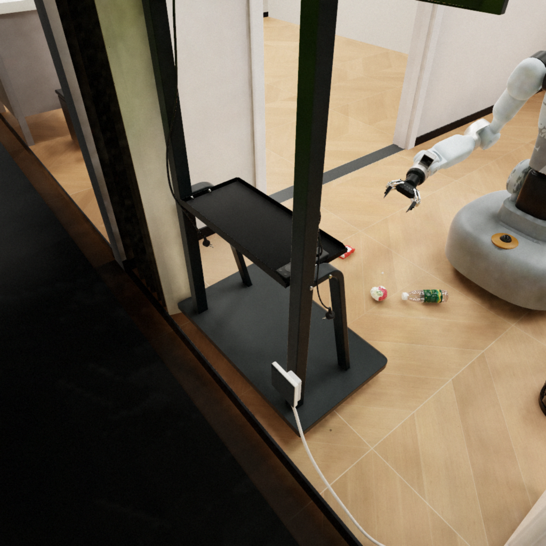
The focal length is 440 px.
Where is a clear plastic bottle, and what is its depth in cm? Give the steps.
Pixel: (433, 293)
Endpoints: (407, 296), (448, 296)
Size in the image = 448 − 407 = 41 px
Actual size ≈ 16.1 cm
Distance from the camera = focal length × actual size / size in the image = 440 × 16.1 / 41 = 172.8 cm
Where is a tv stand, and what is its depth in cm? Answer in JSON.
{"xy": [252, 308], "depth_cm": 165.4}
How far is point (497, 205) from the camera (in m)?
1.861
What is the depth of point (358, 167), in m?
2.680
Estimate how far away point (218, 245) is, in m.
2.098
